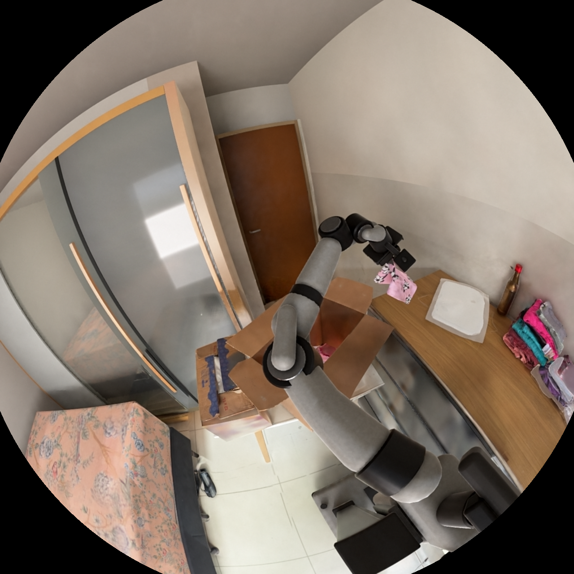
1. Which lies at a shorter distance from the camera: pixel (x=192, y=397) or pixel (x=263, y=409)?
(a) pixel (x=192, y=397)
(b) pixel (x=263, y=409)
b
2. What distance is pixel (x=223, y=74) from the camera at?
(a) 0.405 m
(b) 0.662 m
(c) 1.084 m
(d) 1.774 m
c
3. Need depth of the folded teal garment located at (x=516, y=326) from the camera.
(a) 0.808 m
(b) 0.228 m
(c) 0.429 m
c
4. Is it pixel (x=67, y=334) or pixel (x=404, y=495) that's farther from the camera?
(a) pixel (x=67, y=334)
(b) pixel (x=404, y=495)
a
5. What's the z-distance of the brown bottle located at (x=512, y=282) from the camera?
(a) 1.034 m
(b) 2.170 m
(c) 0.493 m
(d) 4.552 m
c
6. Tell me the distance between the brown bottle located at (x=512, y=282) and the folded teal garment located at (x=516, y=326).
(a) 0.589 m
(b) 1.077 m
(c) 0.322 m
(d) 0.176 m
d
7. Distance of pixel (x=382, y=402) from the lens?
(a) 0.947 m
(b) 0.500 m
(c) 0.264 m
a
